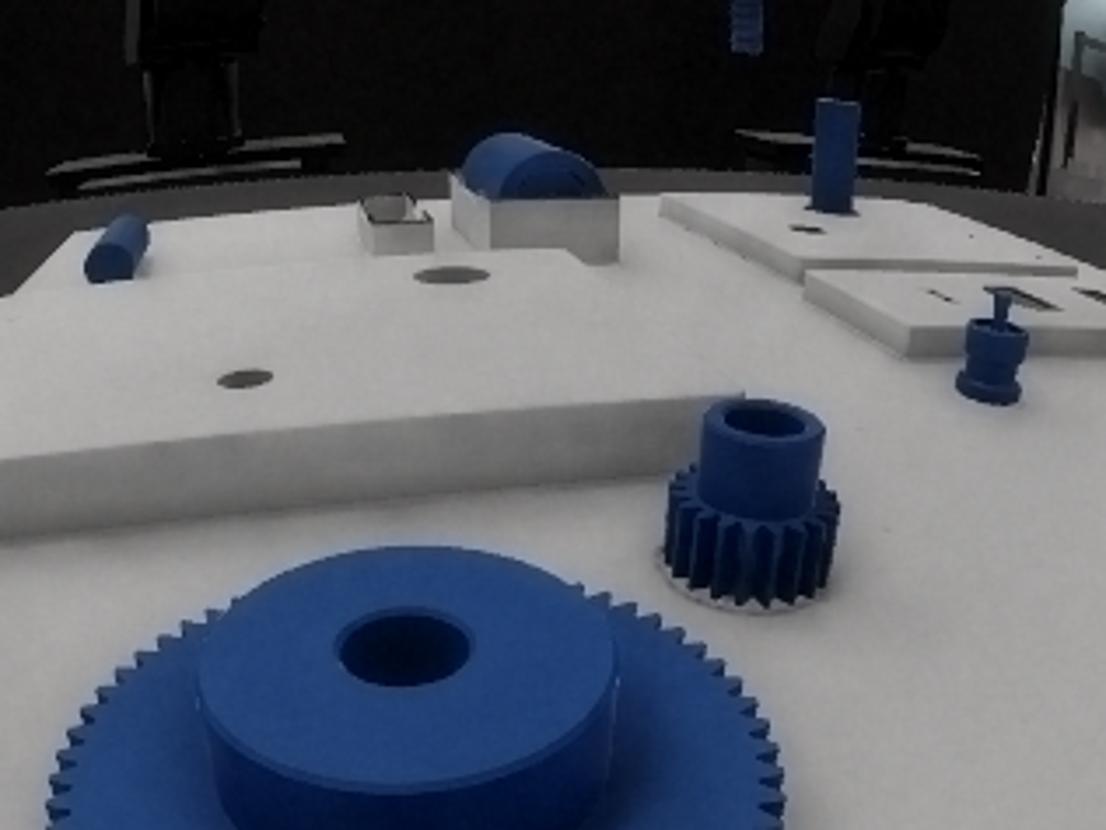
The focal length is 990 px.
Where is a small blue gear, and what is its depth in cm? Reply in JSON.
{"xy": [747, 485], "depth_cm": 11.5}
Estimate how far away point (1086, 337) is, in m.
0.21
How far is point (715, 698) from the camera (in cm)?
8.7
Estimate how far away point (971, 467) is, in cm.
15.5
